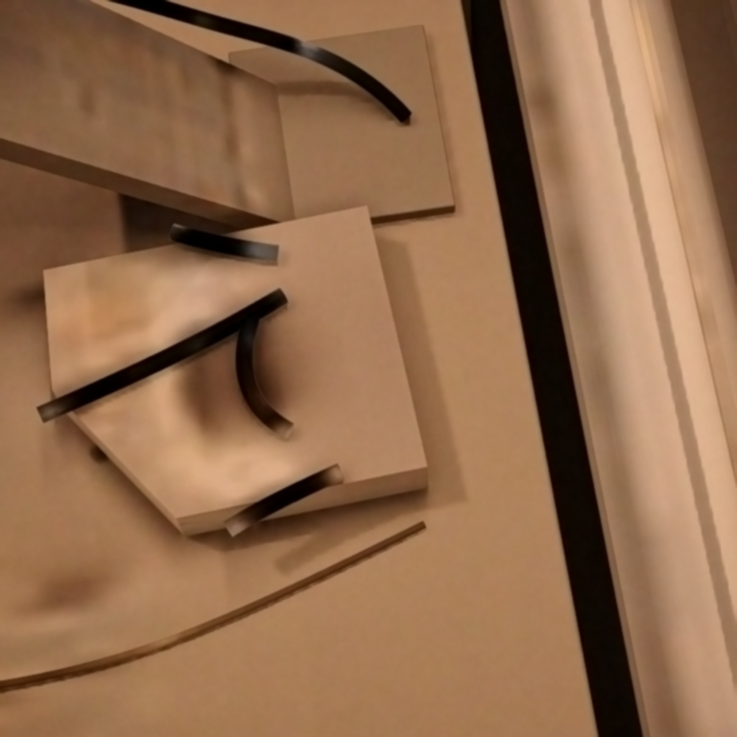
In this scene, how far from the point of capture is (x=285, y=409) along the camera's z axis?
77.8 centimetres

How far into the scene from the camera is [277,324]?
792 mm

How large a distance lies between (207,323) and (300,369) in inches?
1.76

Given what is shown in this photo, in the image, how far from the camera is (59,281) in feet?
2.64

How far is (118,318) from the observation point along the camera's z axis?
796mm

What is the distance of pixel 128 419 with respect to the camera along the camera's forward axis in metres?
0.78

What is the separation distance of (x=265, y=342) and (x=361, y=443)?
6.0cm

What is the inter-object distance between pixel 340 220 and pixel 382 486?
117 millimetres

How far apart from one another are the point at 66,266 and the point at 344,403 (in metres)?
0.14

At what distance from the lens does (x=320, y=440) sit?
0.77 meters

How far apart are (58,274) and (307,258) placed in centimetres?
10.6

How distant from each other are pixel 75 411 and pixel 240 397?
0.224 ft

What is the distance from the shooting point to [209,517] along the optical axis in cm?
77.0

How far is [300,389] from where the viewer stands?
2.561 ft

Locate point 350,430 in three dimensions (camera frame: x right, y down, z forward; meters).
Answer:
(-0.007, 0.025, 0.773)

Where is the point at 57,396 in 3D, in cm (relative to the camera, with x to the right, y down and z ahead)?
(-12.9, 1.2, 78.9)

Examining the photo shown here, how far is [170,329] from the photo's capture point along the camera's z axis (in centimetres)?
79.3

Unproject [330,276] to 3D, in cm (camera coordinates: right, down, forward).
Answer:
(-1.6, -3.8, 79.9)
